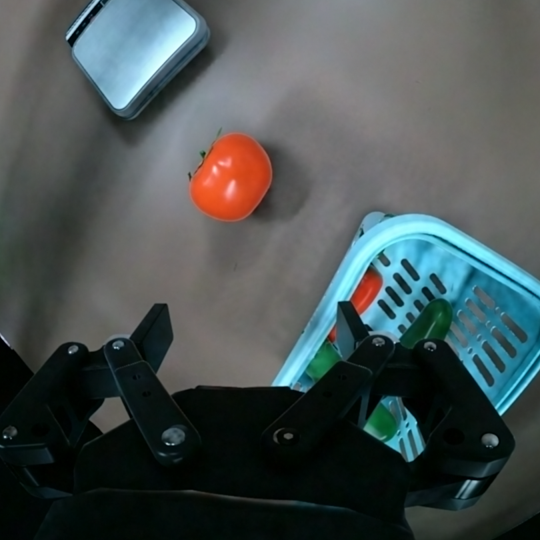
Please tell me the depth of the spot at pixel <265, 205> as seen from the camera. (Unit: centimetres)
33.4 cm.
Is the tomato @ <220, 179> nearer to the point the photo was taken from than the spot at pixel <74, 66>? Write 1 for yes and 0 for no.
1
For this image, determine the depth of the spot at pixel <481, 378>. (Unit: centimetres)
23.7 cm.
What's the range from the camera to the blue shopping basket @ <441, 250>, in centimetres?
31.2 cm.
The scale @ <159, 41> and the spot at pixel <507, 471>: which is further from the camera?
The spot at pixel <507, 471>.
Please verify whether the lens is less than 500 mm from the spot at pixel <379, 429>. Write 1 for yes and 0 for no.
1
